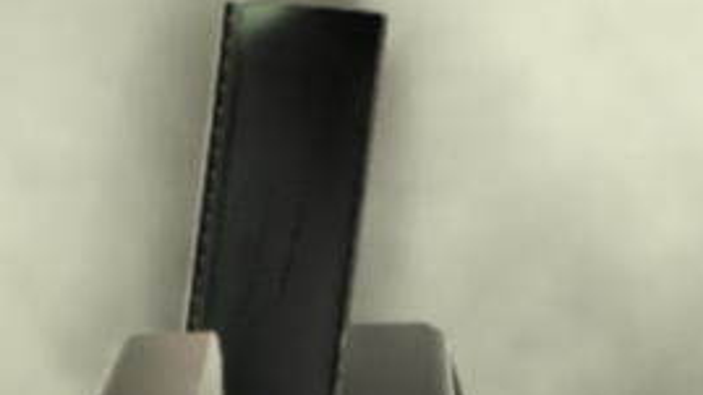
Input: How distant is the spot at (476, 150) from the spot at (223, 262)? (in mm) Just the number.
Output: 44
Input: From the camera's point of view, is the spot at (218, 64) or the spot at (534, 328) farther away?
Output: spot at (534, 328)
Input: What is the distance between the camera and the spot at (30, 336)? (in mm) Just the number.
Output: 195
